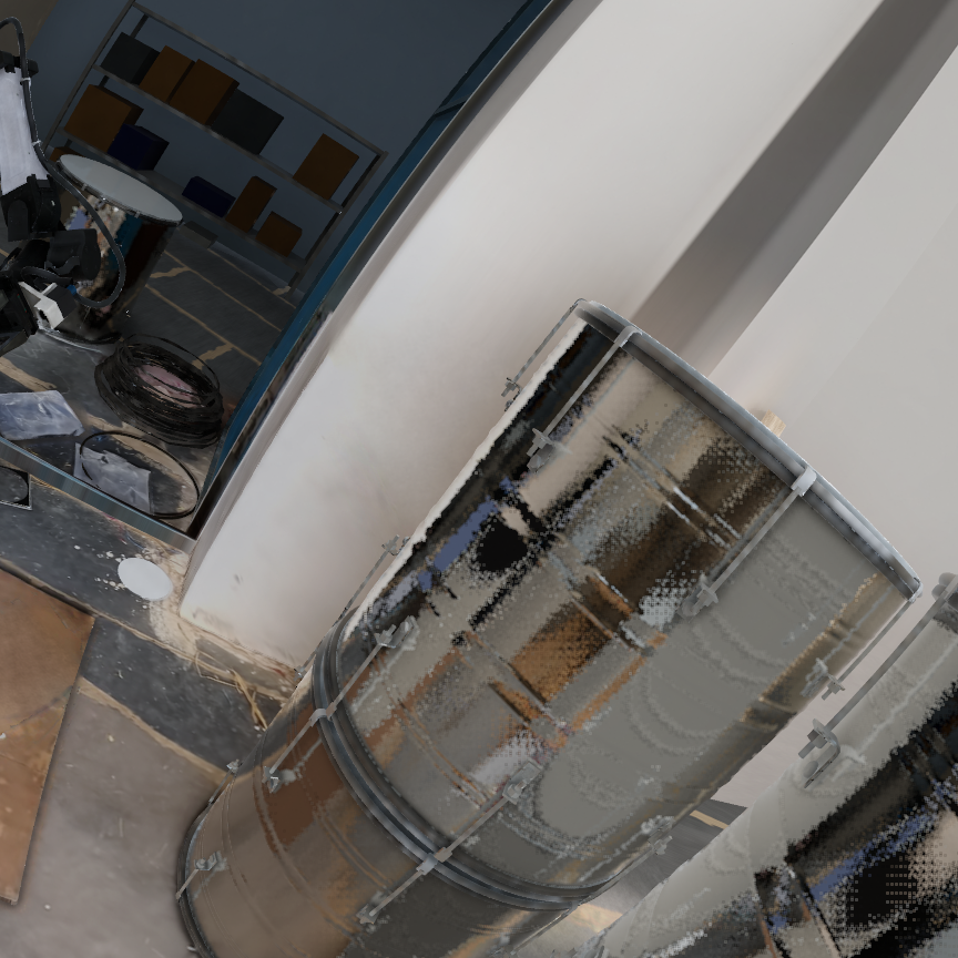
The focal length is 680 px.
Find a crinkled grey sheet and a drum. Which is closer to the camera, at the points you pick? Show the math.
Crinkled grey sheet: at (10, 418), depth ≈ 125.4 cm
Drum: at (536, 621), depth ≈ 50.9 cm
Depths: 50.9 < 125.4
Answer: drum
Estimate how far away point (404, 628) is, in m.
0.579
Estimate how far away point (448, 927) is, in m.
0.587
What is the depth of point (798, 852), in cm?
27.3
